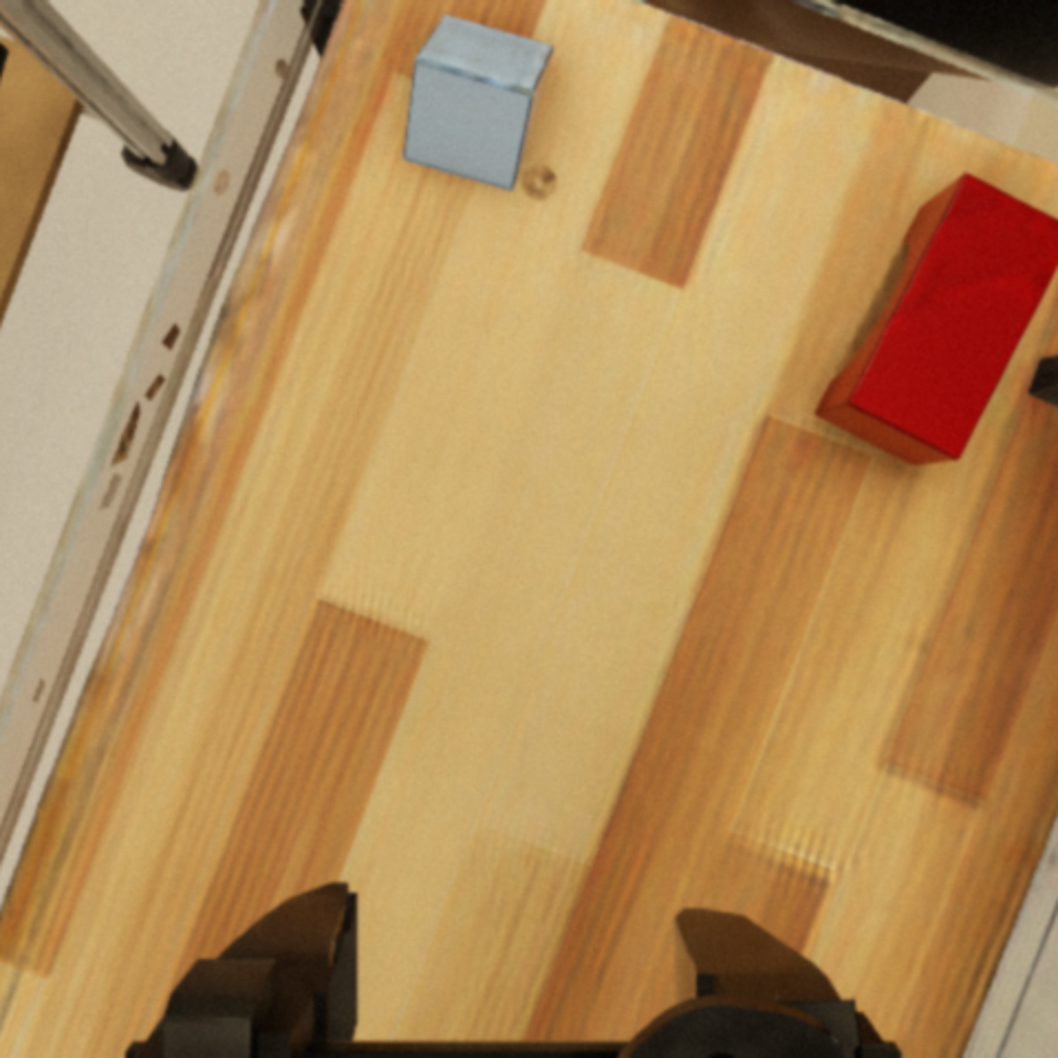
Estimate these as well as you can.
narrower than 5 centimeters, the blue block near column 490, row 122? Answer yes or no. Yes
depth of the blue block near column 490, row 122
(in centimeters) It's 27.2 centimeters away.
